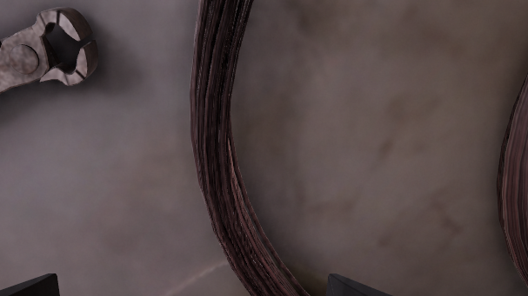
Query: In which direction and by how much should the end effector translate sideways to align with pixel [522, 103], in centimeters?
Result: That's 15.0 cm right.
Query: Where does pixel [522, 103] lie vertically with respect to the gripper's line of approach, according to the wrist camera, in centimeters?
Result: Moving 4.9 cm up aligns it.
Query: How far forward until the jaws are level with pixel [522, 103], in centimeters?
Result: Around 7.8 cm to go.
